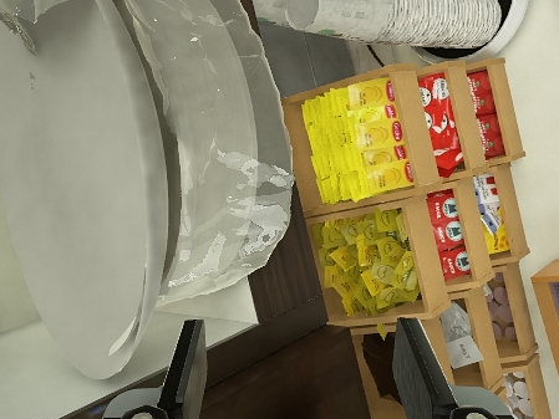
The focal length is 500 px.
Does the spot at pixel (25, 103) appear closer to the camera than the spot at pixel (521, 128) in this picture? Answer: Yes
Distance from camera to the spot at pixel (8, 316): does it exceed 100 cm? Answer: No
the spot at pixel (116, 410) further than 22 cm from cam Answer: No
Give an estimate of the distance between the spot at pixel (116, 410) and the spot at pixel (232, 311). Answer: 21 cm
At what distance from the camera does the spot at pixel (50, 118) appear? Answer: 34 cm
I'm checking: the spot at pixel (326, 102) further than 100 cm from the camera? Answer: No
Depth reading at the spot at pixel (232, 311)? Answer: 33 cm
